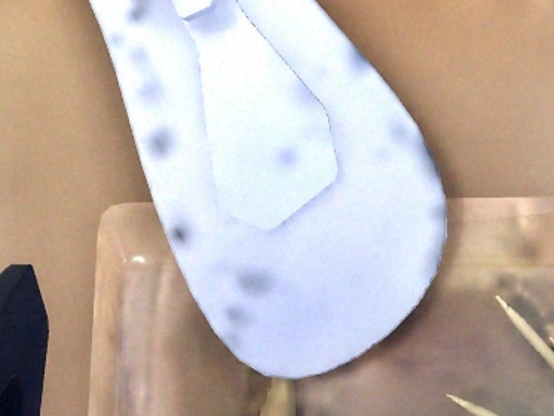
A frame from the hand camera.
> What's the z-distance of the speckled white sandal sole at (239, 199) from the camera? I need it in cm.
14.8 centimeters.
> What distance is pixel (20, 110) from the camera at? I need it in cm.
15.8 centimeters.
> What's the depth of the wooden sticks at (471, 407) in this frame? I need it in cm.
16.3 centimeters.
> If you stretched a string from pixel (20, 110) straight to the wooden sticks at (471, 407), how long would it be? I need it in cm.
9.9 centimeters.
